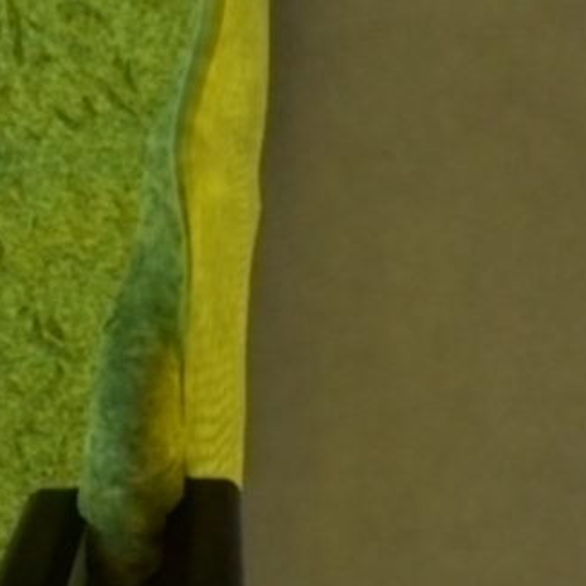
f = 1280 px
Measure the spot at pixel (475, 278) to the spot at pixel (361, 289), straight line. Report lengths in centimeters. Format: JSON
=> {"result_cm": 2.7}
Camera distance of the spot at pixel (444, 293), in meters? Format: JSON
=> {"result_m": 0.311}
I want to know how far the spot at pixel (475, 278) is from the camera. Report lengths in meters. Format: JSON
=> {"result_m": 0.311}
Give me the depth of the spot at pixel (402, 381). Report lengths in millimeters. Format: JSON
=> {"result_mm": 317}
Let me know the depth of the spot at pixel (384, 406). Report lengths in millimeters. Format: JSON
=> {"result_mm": 318}
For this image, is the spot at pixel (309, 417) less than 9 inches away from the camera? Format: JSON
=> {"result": false}
